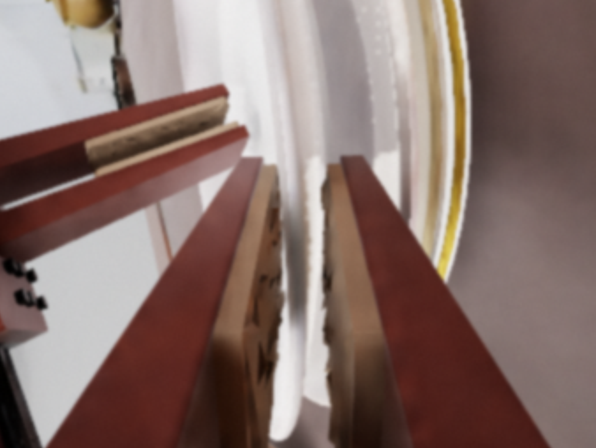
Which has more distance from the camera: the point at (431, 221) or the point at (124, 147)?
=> The point at (124, 147).
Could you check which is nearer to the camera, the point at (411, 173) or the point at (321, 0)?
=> The point at (411, 173).
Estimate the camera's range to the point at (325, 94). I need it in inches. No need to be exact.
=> 3 inches.
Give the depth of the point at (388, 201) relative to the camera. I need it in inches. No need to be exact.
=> 2 inches.
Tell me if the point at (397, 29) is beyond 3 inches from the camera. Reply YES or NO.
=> NO.
